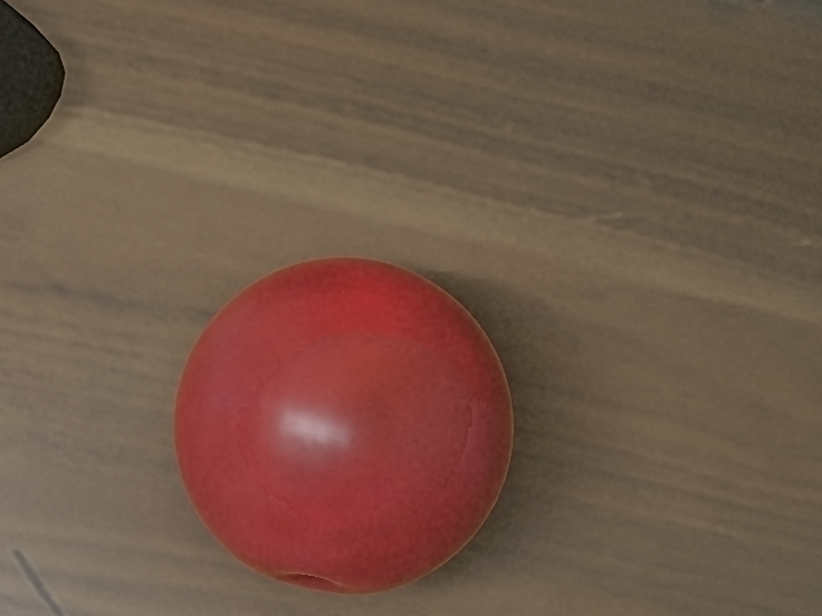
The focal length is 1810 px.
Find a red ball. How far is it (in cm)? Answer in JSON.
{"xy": [286, 417], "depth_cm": 38.0}
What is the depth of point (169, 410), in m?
0.456
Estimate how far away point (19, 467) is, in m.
0.453
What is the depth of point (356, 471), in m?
0.378
